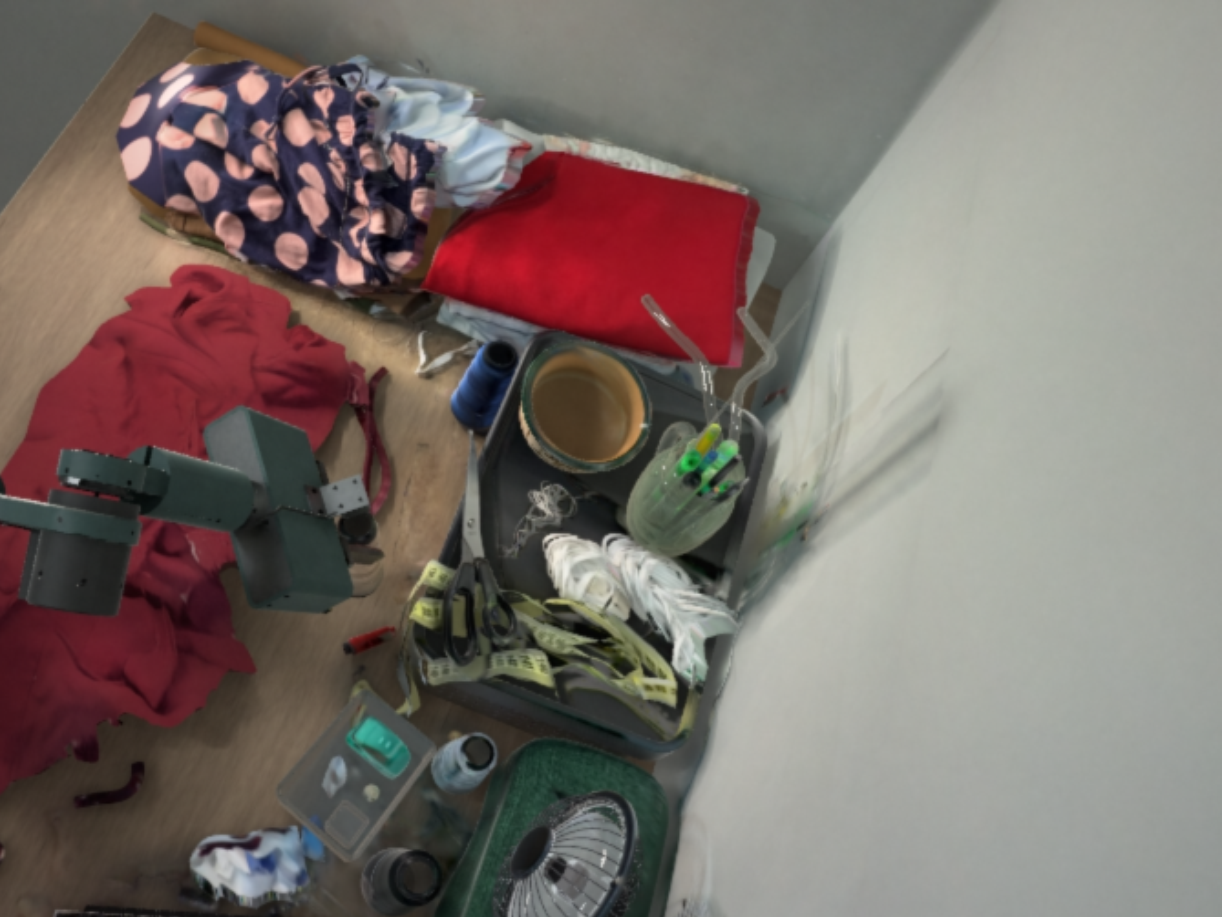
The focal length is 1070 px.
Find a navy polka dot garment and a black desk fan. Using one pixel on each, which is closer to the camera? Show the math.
Navy polka dot garment: at (258, 125), depth ≈ 110.4 cm
Black desk fan: at (581, 901), depth ≈ 72.4 cm
Depths: 72.4 < 110.4
Closer to the camera: black desk fan
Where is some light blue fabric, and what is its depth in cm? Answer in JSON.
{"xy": [483, 147], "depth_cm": 108.9}
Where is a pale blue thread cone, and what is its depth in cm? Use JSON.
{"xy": [442, 768], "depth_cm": 94.7}
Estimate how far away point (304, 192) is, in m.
1.108
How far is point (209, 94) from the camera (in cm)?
106.9
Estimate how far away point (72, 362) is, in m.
1.042
